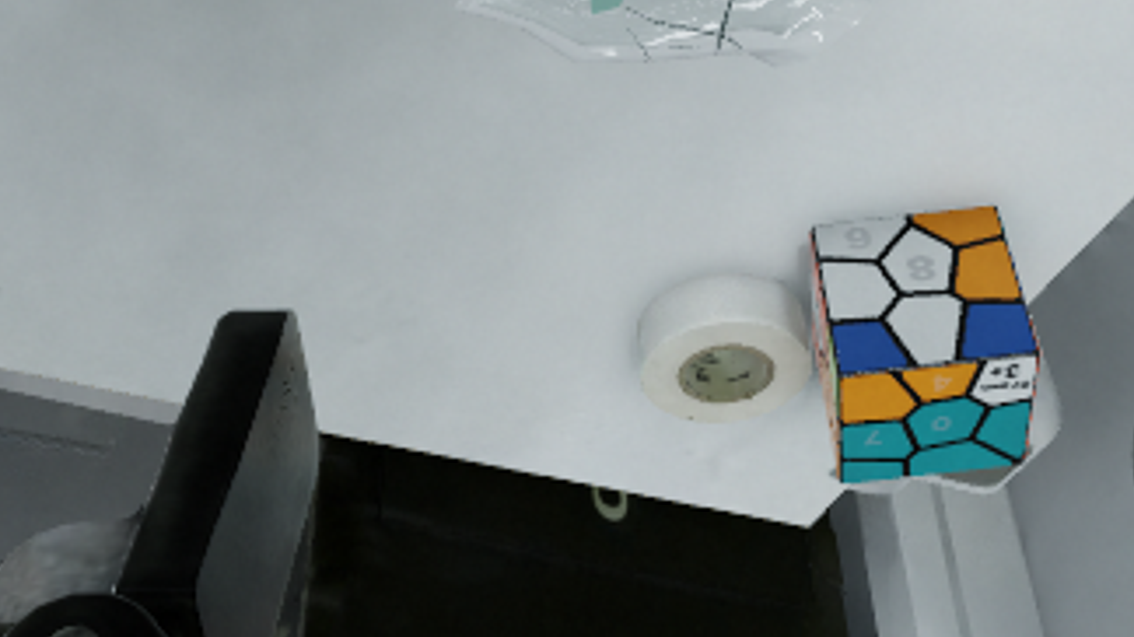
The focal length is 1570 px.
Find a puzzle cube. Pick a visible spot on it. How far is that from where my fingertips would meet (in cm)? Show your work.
Where the fingertips would meet: at (722, 293), depth: about 17.1 cm
Puzzle cube: at (932, 288), depth: about 45.7 cm
Ahead = object depth - fingertip depth = 45.7 - 17.1 = 28.6 cm
Right of the fingertips: about 7.0 cm
Down from the fingertips: about 1.6 cm
Straight-line distance = sqrt(ahead^2 + right^2 + down^2) = sqrt(28.6^2 + 7.0^2 + 1.6^2) = 29.5 cm
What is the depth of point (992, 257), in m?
0.463
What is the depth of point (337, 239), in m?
0.467
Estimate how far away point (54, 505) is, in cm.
136.5
